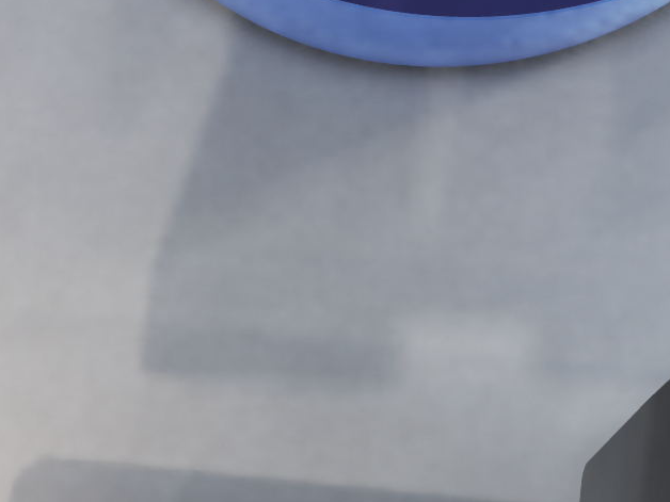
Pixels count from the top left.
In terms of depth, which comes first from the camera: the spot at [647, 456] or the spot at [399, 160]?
spot at [647, 456]
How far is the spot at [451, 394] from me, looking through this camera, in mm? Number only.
141
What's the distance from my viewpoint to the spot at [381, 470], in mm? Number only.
140
